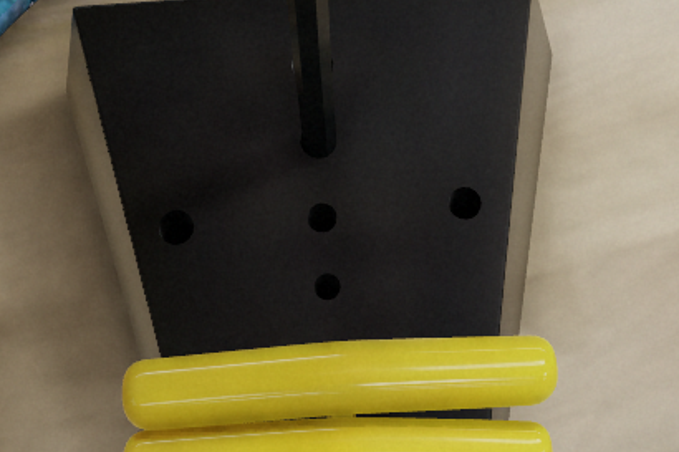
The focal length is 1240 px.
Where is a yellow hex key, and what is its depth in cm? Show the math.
Position in the image: (350, 393)
Edges: (122, 393), (556, 365)
Apparent size = √((556 - 122)² + (393 - 365)²) = 435 px
Actual size ≈ 7.8 cm
Depth = focal length · actual size / apparent size = 1240 · 7.8 / 435 = 22.2 cm
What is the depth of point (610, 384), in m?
0.350
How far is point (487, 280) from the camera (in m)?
0.328
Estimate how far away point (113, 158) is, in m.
0.335
